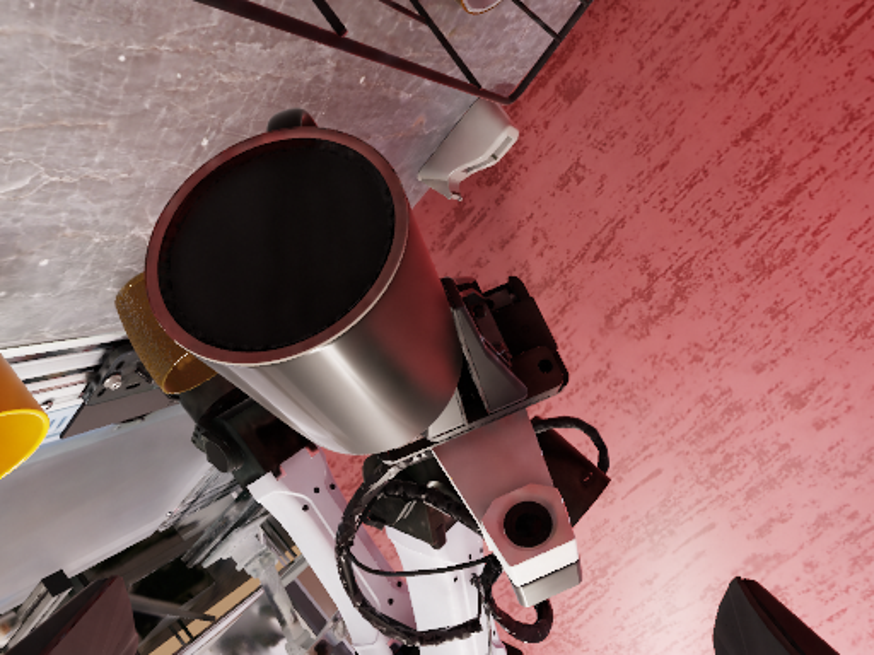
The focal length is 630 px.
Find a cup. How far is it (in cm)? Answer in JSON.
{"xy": [359, 319], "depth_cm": 16.4}
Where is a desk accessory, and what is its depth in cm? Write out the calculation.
Pixel: (478, 147)
Edge pixels: (438, 192), (503, 110)
Size in the image = √((503 − 438)² + (192 − 110)²) = 105 px
Actual size ≈ 11.1 cm
Distance from the camera = focal length × actual size ÷ size in the image = 630 × 11.1 ÷ 105 = 66.6 cm
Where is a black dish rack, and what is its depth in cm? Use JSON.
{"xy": [354, 48], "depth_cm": 25.3}
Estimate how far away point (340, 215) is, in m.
0.182
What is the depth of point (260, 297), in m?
0.175
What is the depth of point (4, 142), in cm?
31.5
